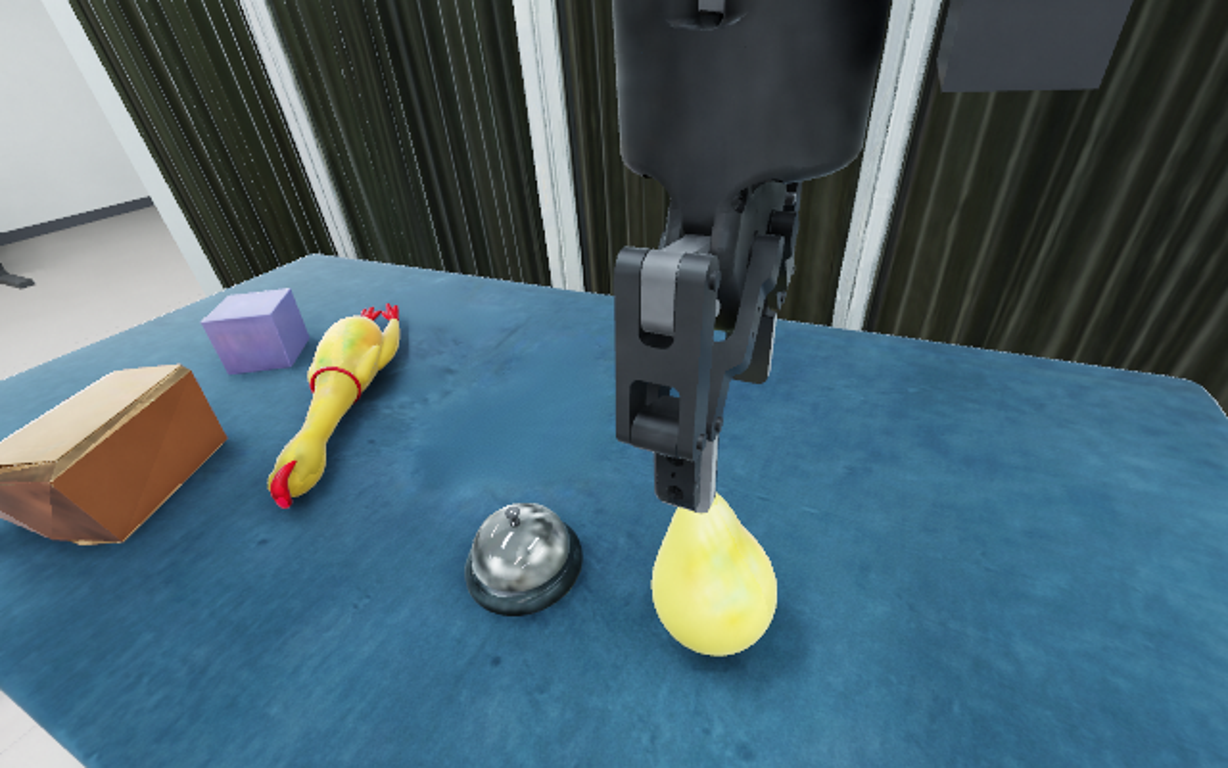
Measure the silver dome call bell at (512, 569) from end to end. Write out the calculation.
Actual size ≈ 7.3 cm
Opposite edges: (478, 604), (561, 521)
Apparent size = sqrt((561 - 478)^2 + (604 - 521)^2) = 117 px
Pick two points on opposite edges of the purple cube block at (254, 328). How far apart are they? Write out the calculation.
Actual size ≈ 9.2 cm
Opposite edges: (250, 293), (260, 370)
Apparent size = sqrt((260 - 250)^2 + (370 - 293)^2) = 78 px
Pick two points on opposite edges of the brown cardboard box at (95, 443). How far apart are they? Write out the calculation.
Actual size ≈ 11.3 cm
Opposite edges: (68, 399), (143, 520)
Apparent size = sqrt((143 - 68)^2 + (520 - 399)^2) = 142 px
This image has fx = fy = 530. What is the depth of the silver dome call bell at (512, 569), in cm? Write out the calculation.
Depth = focal length * actual size / apparent size = 530 * 7.3 / 117 = 33.1 cm
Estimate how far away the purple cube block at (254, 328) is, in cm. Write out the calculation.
Depth = focal length * actual size / apparent size = 530 * 9.2 / 78 = 62.5 cm
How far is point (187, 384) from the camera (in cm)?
45.8
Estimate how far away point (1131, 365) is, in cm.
56.8
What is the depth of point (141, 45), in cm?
104.0
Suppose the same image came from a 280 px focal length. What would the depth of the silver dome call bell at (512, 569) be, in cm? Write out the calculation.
Depth = focal length * actual size / apparent size = 280 * 7.3 / 117 = 17.5 cm
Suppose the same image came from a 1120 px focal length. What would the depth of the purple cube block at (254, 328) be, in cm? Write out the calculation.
Depth = focal length * actual size / apparent size = 1120 * 9.2 / 78 = 132.1 cm
